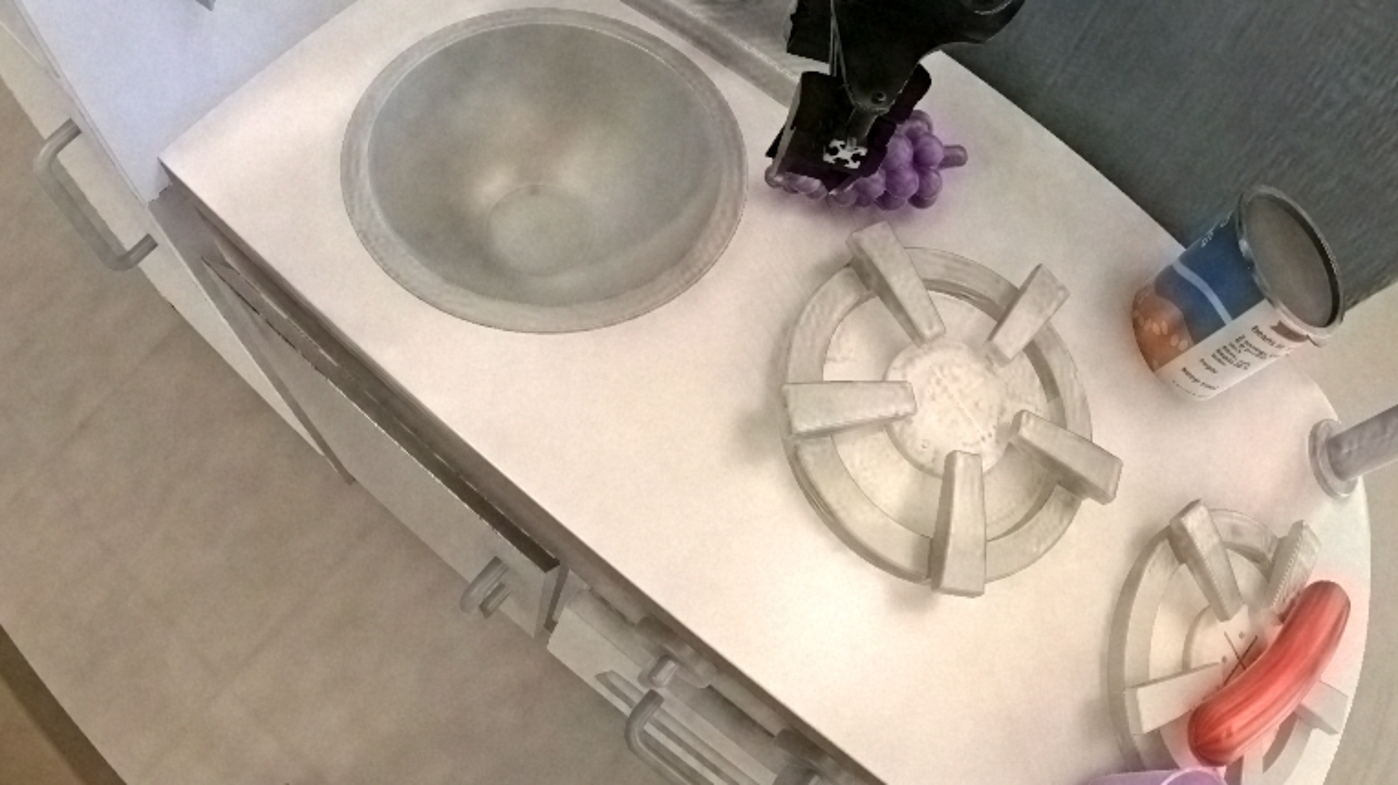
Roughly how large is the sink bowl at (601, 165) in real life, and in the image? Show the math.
Physical size ≈ 16.1 cm
Edges: (340, 171), (747, 171)
Size in the image = 747 − 340 = 407 px
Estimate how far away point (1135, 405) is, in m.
0.30
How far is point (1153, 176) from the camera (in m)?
0.37
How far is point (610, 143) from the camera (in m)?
0.37
